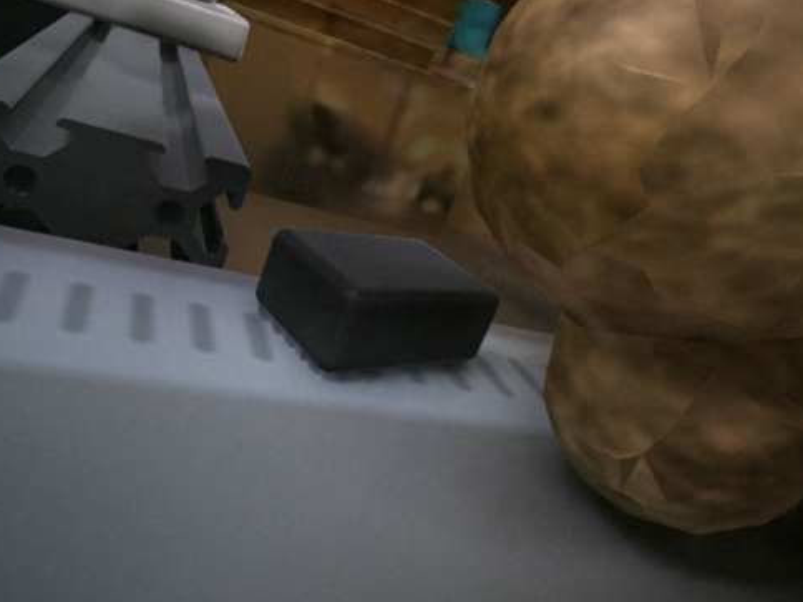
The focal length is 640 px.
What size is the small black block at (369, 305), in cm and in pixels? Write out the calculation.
Real size ≈ 5.1 cm
Edges: (255, 295), (494, 317)
Size in pixels = √((494 − 255)² + (317 − 295)²) = 240 px
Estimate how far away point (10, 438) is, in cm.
8.0
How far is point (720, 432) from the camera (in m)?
0.087
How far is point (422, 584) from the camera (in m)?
0.081
